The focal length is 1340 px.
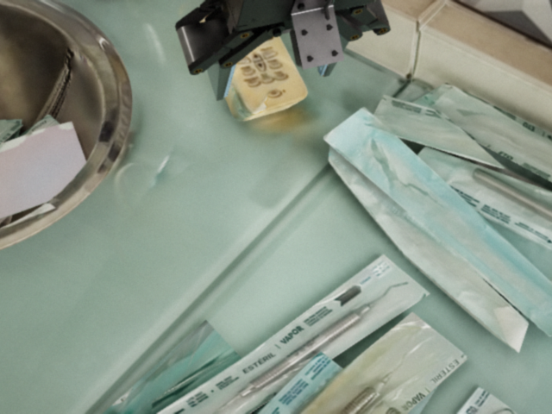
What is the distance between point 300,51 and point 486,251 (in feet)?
0.59

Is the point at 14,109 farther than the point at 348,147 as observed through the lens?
Yes

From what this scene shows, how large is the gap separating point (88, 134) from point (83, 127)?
1.2 centimetres

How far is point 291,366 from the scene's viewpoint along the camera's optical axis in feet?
2.64

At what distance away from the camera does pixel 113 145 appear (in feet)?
3.04

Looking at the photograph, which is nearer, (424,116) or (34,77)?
(424,116)

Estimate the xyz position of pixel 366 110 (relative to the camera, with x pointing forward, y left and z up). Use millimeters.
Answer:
(908, -62, 65)

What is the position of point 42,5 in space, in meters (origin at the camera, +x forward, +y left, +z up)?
(1.023, 0.179, 0.154)

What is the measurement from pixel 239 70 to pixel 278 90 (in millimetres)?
33

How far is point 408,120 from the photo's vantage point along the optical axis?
912 millimetres

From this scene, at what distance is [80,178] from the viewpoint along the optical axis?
90.7cm

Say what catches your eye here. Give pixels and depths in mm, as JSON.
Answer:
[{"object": "blue pouch", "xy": [314, 376], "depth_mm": 799}, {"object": "yellowed pouch", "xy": [378, 373], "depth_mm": 801}]

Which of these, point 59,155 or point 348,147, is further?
point 59,155

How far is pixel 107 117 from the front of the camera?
94.9 cm

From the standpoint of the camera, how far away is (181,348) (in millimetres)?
816

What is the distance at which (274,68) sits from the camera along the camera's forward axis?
3.130ft

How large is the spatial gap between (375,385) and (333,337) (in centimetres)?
4.4

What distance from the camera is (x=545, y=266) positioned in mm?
864
